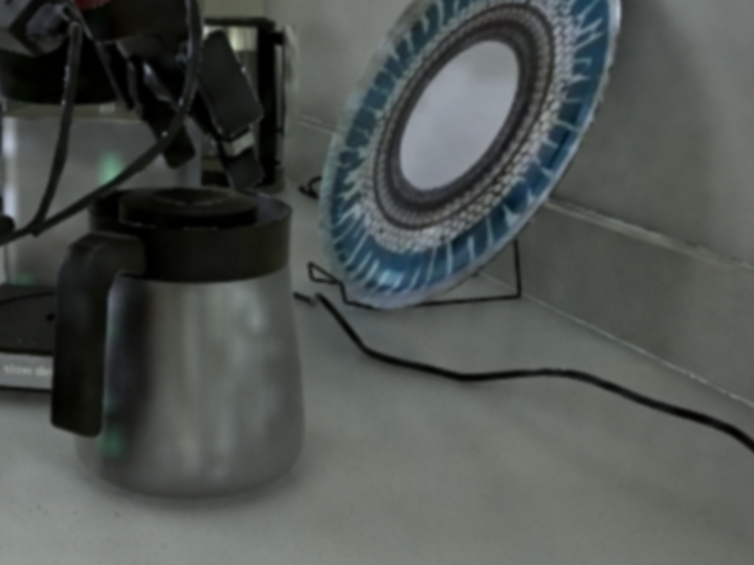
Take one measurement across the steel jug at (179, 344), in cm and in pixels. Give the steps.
Physical size ≈ 16.8 cm
Edge pixels: (174, 500), (183, 229)
Size in the image = √((183 − 174)² + (500 − 229)²) = 271 px
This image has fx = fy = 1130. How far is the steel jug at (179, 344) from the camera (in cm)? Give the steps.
Depth = focal length × physical size ÷ size in the image = 1130 × 16.8 ÷ 271 = 70.1 cm
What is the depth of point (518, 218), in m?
0.993
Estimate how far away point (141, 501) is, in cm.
70.2
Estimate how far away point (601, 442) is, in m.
0.809
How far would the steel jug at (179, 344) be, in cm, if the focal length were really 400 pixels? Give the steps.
Depth = focal length × physical size ÷ size in the image = 400 × 16.8 ÷ 271 = 24.8 cm
